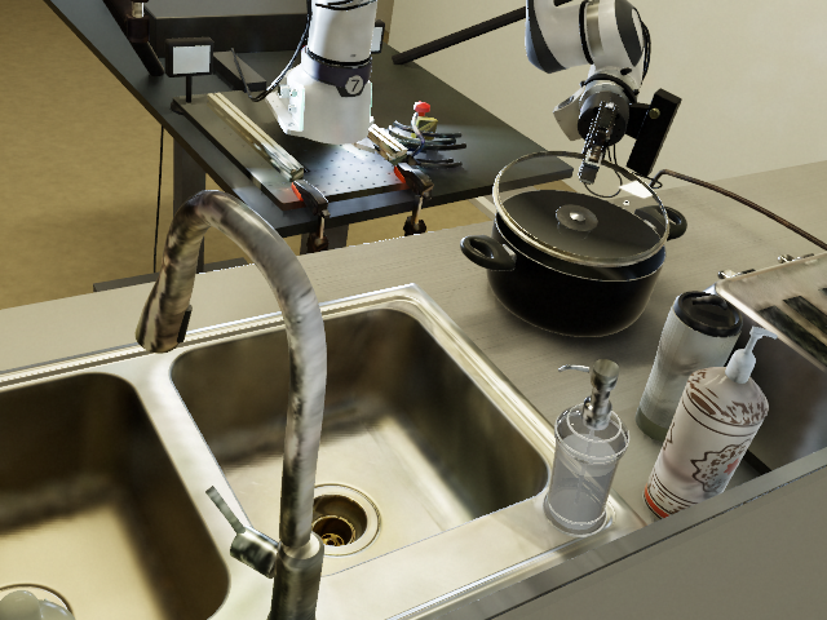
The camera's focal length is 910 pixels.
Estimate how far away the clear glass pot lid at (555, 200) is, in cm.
125.2
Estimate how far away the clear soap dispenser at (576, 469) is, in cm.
92.5
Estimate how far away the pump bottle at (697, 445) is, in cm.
89.8
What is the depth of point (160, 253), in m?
2.934
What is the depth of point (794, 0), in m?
2.781
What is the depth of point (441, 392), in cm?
121.2
